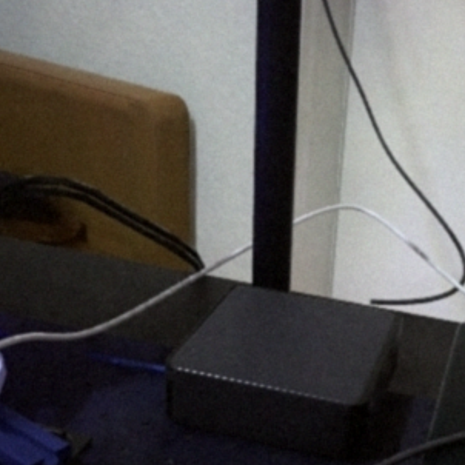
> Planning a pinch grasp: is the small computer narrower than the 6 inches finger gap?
Yes
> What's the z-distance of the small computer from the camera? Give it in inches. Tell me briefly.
It's about 17.8 inches away.
